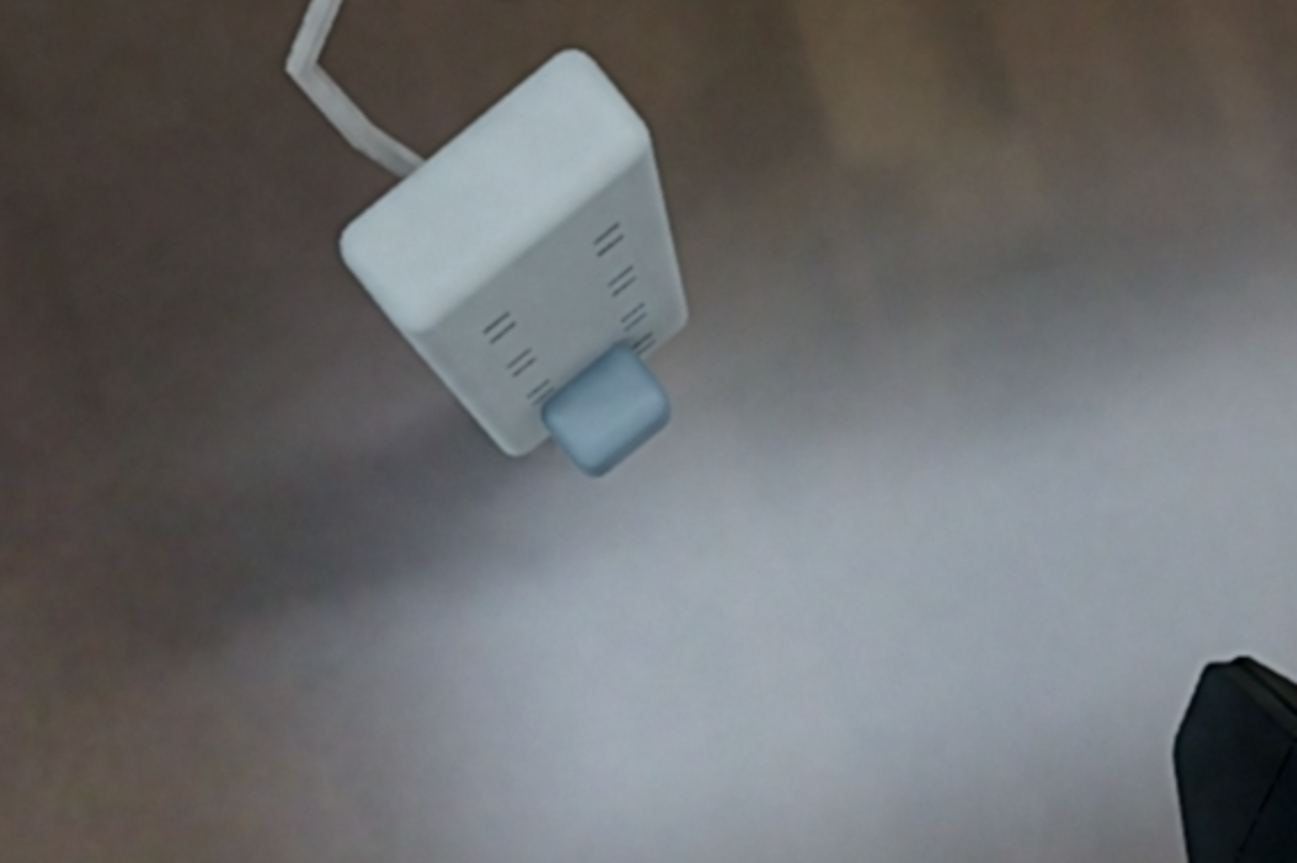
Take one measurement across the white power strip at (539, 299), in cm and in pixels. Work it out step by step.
True span ≈ 6.9 cm
Edge pixels: (443, 378), (662, 199)
Span in pixels = √((662 − 443)² + (378 − 199)²) = 283 px
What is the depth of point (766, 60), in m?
0.807
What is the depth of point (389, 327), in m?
0.796
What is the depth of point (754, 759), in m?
0.784
